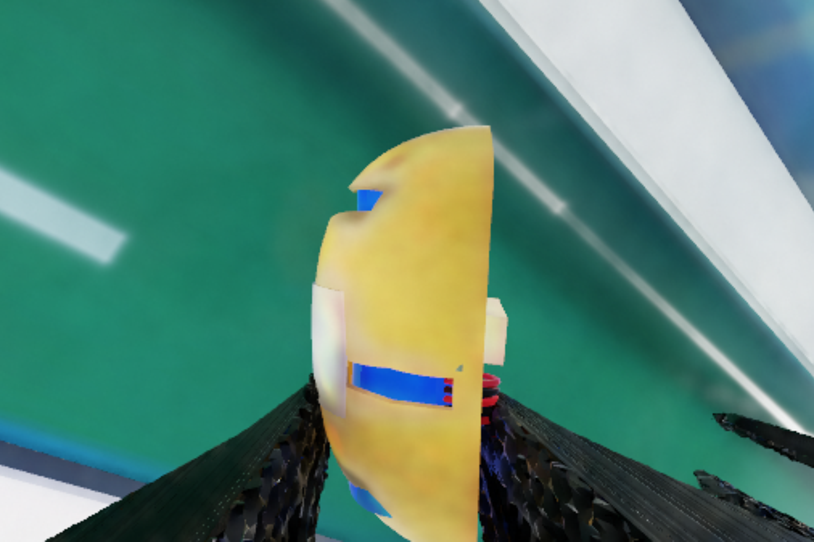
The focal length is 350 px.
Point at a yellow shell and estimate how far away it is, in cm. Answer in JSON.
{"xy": [407, 230], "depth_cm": 6.2}
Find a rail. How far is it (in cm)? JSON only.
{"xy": [690, 114], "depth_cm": 22.6}
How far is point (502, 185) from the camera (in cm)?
19.9
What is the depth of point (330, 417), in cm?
7.5
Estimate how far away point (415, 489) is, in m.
0.067
